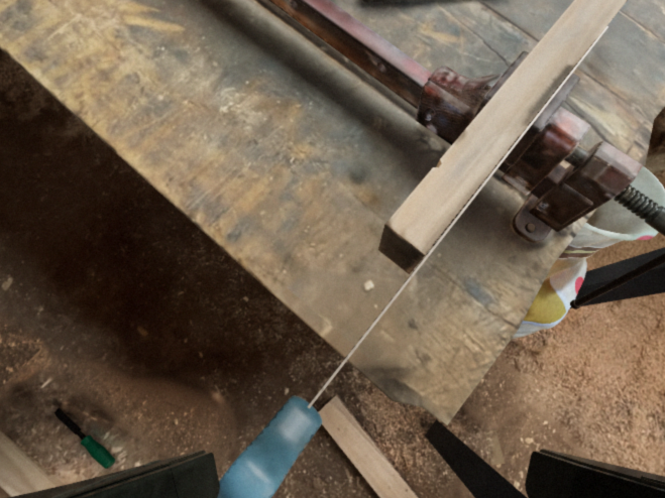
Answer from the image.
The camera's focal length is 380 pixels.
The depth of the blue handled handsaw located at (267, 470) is 14 cm.
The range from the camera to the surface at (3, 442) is 105 cm.
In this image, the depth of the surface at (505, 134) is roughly 22 cm.
